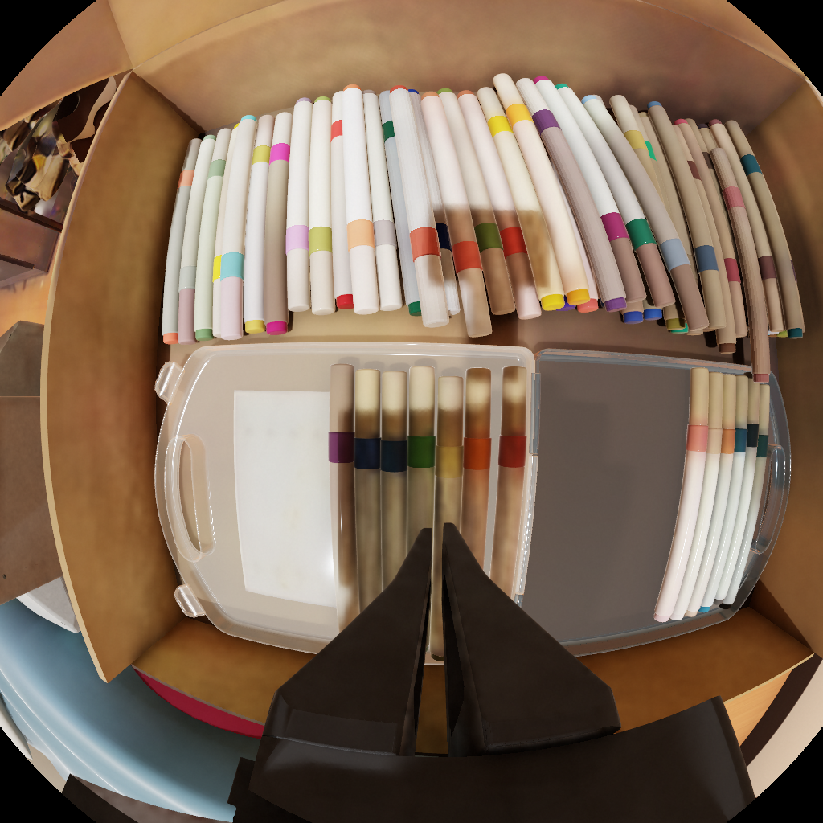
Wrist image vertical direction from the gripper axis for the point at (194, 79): up
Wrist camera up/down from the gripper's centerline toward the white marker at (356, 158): up
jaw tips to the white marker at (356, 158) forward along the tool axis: 7.5 cm
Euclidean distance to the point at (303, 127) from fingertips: 19.5 cm
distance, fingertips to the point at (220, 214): 17.2 cm
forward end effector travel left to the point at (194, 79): 7.5 cm
